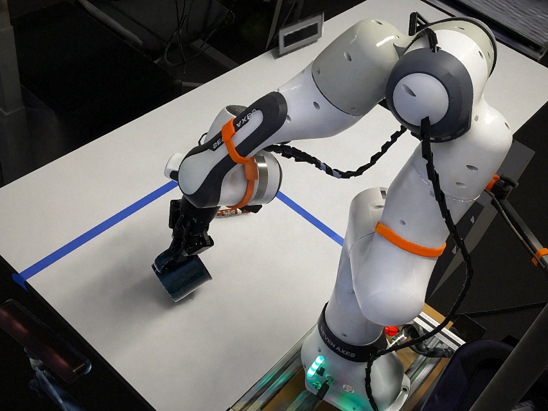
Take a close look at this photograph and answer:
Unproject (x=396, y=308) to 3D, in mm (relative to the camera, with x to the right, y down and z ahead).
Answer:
(180, 152, 951)

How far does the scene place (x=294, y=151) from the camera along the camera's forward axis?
3.268 feet

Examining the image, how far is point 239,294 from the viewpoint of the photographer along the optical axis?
4.662 feet

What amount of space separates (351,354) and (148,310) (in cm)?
45.0

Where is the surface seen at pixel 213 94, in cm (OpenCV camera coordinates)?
(-17.8, -32.7, 189.5)

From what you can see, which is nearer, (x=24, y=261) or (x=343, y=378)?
(x=343, y=378)

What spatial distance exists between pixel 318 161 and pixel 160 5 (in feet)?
6.030

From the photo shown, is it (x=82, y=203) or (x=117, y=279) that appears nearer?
(x=117, y=279)

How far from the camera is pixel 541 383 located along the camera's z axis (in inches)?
43.89

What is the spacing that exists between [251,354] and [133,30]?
5.169 feet

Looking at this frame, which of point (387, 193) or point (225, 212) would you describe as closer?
point (387, 193)

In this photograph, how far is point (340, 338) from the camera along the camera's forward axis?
3.786ft

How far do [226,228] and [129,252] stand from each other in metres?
0.241

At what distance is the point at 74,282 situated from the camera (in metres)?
1.364

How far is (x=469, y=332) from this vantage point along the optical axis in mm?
1406

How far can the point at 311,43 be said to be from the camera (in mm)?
2178

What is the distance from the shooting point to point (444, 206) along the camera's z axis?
0.837 m
